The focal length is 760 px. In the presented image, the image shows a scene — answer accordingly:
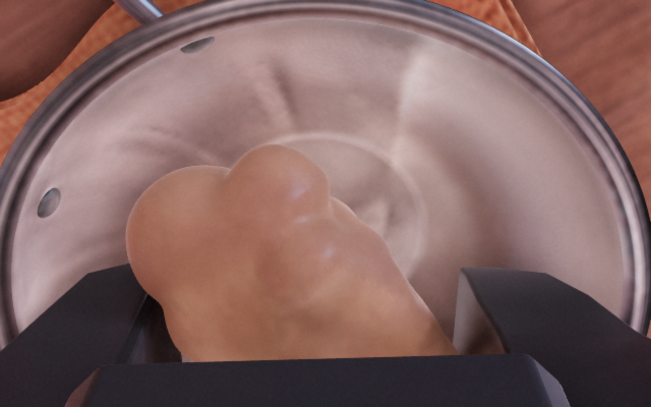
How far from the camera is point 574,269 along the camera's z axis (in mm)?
125

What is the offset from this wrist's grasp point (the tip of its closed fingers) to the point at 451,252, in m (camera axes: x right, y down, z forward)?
(0.024, -0.007, 0.025)

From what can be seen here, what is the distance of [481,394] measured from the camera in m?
0.04

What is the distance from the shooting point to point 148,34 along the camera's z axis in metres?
0.09

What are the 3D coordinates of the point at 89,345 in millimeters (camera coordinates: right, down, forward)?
(-27, 16, 87)

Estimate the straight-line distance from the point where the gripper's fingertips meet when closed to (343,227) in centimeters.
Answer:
2.8

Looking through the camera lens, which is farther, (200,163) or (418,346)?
(200,163)

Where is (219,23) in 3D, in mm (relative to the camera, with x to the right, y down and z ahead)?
(-13, -22, 93)

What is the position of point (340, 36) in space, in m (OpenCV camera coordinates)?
(0.002, -0.025, 0.111)

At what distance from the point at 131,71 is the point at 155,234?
2.3 centimetres

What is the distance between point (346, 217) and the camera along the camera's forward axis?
9.3 cm

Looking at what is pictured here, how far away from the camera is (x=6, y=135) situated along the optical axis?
131 mm

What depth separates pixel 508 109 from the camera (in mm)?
115

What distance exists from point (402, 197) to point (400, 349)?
4.7 cm

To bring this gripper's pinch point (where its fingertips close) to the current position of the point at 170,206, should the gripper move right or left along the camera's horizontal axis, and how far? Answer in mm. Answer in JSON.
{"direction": "left", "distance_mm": 18}

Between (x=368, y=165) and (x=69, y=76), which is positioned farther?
(x=368, y=165)

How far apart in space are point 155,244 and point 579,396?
0.05 meters

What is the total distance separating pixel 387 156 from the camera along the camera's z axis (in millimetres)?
133

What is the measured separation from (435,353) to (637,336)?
0.084 feet

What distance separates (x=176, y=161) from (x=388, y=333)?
0.181ft

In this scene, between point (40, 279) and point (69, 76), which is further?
point (40, 279)

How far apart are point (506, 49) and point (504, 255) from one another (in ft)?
0.17

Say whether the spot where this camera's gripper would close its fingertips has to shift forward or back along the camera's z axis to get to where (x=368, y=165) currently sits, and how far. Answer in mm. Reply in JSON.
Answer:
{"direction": "forward", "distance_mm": 19}

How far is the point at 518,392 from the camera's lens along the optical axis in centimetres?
3.9

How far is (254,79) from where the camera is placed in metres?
0.12
